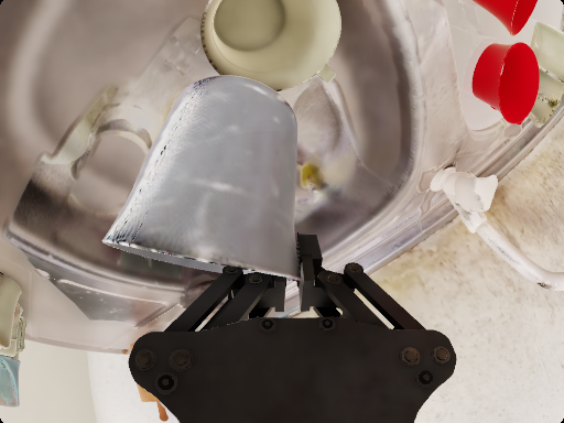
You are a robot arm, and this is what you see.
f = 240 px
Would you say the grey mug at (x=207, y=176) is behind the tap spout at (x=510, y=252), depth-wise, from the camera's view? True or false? false
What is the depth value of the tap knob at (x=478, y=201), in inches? approximately 7.3 in
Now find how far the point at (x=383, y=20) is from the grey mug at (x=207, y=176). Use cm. approximately 15.3 cm
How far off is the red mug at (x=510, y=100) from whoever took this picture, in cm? approximately 16.5 cm
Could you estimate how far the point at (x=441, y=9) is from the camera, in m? approximately 0.096 m
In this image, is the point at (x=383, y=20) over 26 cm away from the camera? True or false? false
